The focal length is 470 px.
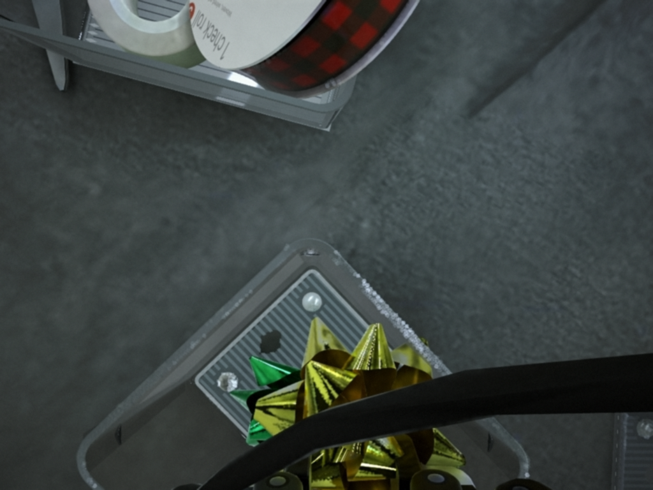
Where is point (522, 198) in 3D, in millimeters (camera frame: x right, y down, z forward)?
(88, -21, 210)

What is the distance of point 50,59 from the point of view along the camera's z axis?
0.197 meters

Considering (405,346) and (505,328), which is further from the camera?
(505,328)

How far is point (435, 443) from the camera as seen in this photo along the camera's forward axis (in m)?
0.130

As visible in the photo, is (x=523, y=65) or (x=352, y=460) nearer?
(x=352, y=460)

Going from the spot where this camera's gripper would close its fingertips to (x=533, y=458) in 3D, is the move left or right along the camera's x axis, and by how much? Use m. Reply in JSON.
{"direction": "right", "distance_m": 0.088}

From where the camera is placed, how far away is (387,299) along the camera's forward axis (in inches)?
8.32

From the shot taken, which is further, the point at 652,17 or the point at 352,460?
the point at 652,17

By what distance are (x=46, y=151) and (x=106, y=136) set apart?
28 millimetres

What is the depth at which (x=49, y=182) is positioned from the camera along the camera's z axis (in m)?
0.207

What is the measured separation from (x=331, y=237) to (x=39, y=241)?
13.0 centimetres

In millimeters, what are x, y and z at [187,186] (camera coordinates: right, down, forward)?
(-62, -26, 208)

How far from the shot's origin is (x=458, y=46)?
0.208m

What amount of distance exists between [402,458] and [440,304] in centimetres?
9.5

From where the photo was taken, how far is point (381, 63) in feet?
0.682

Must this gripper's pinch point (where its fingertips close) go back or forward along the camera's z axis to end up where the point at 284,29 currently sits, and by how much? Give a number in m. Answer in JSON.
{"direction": "back", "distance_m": 0.025}

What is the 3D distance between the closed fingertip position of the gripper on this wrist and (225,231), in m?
0.105

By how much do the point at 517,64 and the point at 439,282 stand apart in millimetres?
101

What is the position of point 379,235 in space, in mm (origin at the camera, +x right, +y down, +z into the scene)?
(24, -4, 210)

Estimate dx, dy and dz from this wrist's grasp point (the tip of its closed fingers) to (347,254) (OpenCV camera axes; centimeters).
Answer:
(0.2, -6.4, 5.3)

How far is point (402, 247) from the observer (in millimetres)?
210

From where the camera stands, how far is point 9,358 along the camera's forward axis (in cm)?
21.0

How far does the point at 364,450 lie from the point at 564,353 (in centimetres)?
12.8

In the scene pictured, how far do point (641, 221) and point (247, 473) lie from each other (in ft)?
0.714

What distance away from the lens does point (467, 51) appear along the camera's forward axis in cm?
20.8
